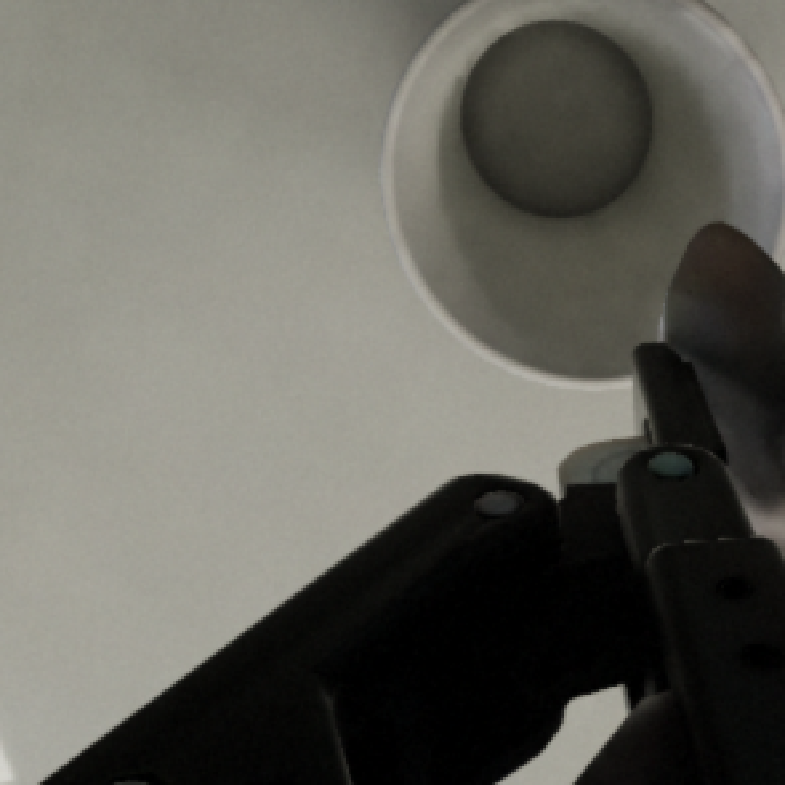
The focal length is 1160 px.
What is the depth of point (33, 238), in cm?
35.3
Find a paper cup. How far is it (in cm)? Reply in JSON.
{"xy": [565, 203], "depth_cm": 35.3}
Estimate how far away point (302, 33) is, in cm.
34.2
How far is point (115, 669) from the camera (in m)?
0.390
